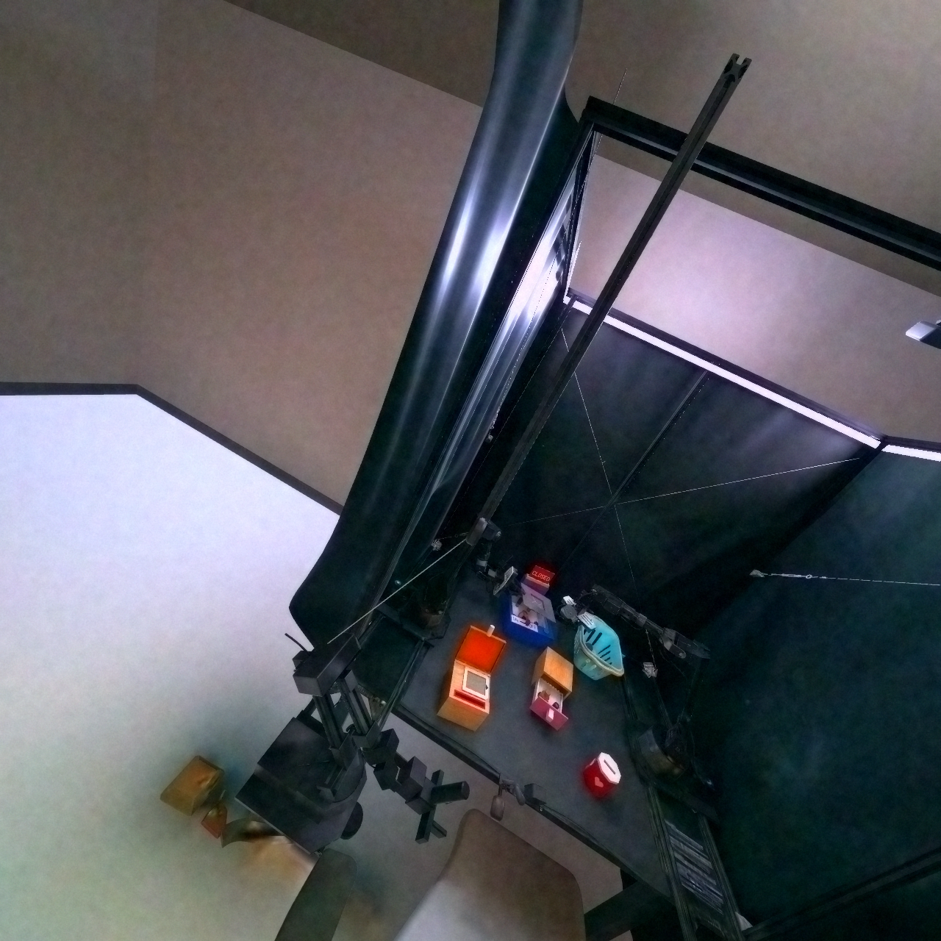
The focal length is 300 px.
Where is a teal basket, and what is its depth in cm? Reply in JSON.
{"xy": [617, 664], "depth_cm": 121.8}
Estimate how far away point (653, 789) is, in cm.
93.4
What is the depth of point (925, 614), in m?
0.74
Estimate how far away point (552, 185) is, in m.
0.44
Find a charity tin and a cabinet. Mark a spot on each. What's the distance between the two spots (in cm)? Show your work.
Charity tin: at (601, 772), depth ≈ 85.1 cm
Cabinet: at (551, 665), depth ≈ 108.8 cm
Difference in the image plane ≈ 16.9 cm
Depth difference = 108.8 − 85.1 = 23.7 cm
Total distance = √(difference in the image plane² + depth difference²) = √(16.9² + 23.7²) = 29.1 cm
